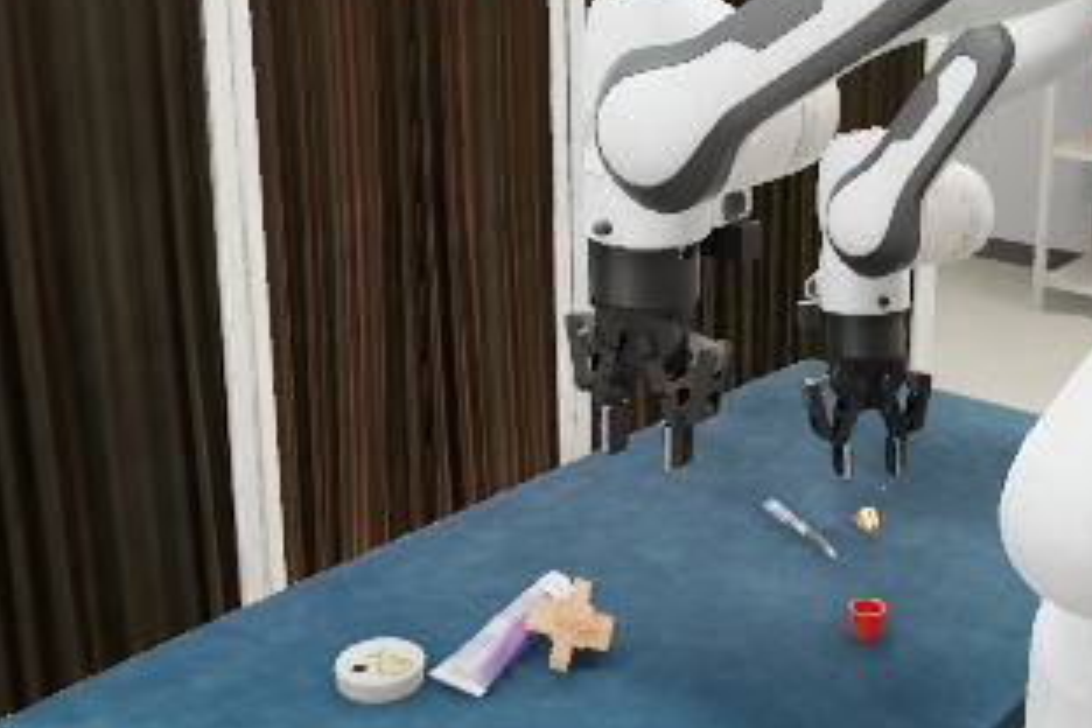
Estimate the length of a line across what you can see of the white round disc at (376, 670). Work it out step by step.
Actual size ~ 6.9 cm
Endpoints: (336, 670), (422, 670)
Size in the image = 422 - 336 = 86 px
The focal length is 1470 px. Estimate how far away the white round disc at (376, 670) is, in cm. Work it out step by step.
Distance = focal length * actual size / size in the image = 1470 * 6.9 / 86 = 117.9 cm
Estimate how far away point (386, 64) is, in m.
1.611
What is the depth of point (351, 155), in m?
1.588
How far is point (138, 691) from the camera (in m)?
1.197
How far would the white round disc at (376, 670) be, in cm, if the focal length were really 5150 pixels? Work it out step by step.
Distance = focal length * actual size / size in the image = 5150 * 6.9 / 86 = 413.2 cm
